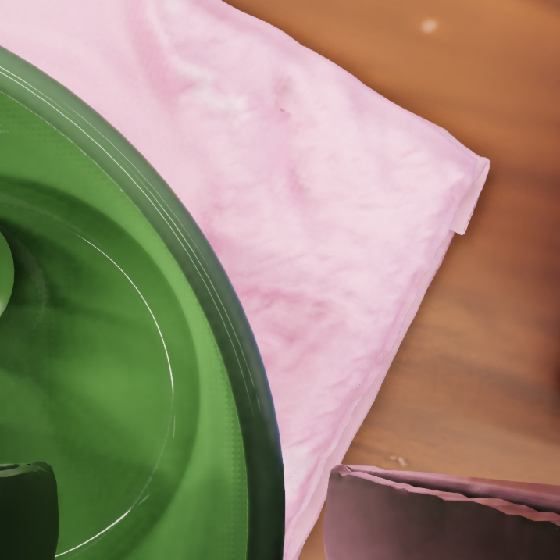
What forward distance along the gripper's pointing direction separates the fingertips from the spot at pixel (110, 333)? Round it. Answer: 8 centimeters.
What lateral offset do the fingertips have to make up to be aligned with the spot at pixel (65, 27)? Round it. Answer: From here, 3 centimeters to the left.
how far is the hand from the spot at pixel (486, 159) at the finger tips
Round it. Answer: The fingertips are 13 centimeters from the spot at pixel (486, 159).
Is the target, the spot at pixel (110, 333), left or right of where the fingers are? Answer: Left, that's it.
